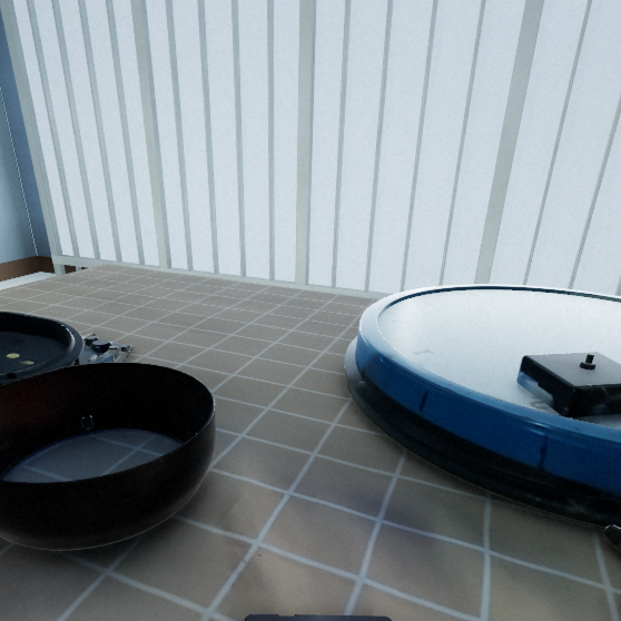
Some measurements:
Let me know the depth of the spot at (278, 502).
About 25.0 centimetres.
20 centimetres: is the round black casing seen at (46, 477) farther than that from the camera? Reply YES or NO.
YES.
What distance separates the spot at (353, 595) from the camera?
About 19.2 centimetres.
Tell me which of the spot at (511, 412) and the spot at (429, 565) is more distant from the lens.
The spot at (511, 412).
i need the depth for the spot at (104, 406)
About 31.3 centimetres.
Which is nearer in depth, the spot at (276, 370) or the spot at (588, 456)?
The spot at (588, 456).
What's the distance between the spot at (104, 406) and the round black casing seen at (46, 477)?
About 6.7 centimetres.
